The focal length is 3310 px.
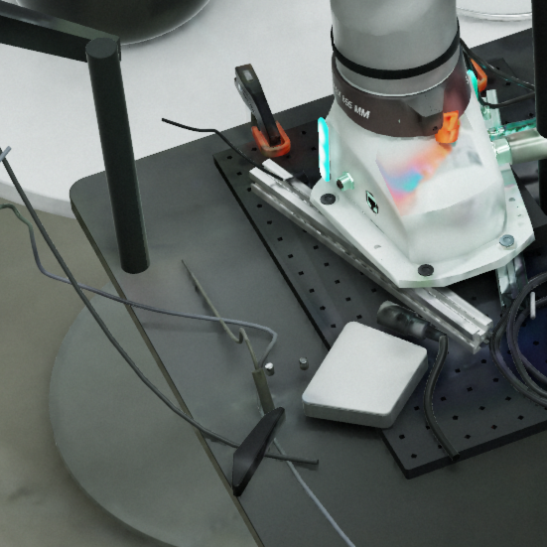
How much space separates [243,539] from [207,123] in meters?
0.719

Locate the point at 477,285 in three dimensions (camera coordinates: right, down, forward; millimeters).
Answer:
(184, 11, 2986)

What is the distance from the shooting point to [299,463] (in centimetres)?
286.5

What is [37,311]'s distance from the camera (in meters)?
4.310

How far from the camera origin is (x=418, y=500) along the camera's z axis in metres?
2.822

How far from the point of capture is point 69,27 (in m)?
2.907

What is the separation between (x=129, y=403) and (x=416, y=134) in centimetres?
130.1

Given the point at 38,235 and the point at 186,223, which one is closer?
the point at 186,223

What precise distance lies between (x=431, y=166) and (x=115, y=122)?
11.08 inches

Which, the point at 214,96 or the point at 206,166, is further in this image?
the point at 214,96

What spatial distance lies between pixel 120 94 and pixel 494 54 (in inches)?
18.79

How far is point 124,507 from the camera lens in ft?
13.215

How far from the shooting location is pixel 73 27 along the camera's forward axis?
290.6cm

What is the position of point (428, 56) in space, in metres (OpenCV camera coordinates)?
(0.135, -0.189, 2.884)

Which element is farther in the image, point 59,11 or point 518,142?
point 59,11

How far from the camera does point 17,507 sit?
4067mm

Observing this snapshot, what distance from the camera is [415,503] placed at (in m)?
2.820

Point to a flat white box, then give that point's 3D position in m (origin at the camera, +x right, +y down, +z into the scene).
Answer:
(352, 374), at (0.069, 0.088, 2.888)
